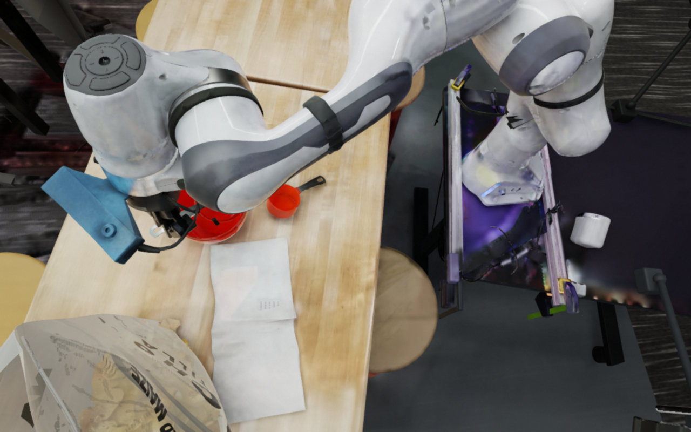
In this picture, how far from the camera is the measuring cup at (x=280, y=204)? No need to be exact. Spell it out.
Eighty-three centimetres
Tell me: the white cylinder at (x=594, y=231) or the white paper napkin at (x=261, y=386), which is nearer the camera?
The white paper napkin
Between the spot at (x=588, y=123) and the spot at (x=391, y=40), what's closest to the camera?
The spot at (x=391, y=40)
is the camera less than 80 centimetres away from the spot at (x=185, y=95)
(yes/no)
Yes
What is the distance between the camera and the spot at (x=387, y=322)? No need to be exact. Spell it out.
One hundred nine centimetres
